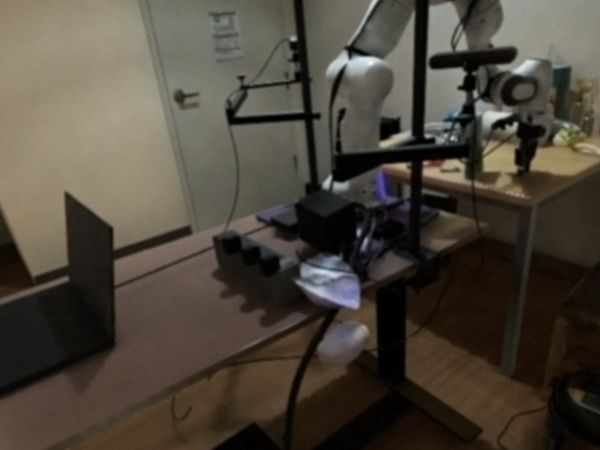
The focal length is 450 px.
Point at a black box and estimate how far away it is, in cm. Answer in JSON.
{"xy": [318, 231], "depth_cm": 108.8}
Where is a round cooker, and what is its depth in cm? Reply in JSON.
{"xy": [594, 404], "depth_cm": 122.6}
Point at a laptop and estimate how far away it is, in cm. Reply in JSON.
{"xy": [6, 345], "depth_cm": 86.8}
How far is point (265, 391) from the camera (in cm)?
177.6
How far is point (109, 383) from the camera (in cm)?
76.8
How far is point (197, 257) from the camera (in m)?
1.20
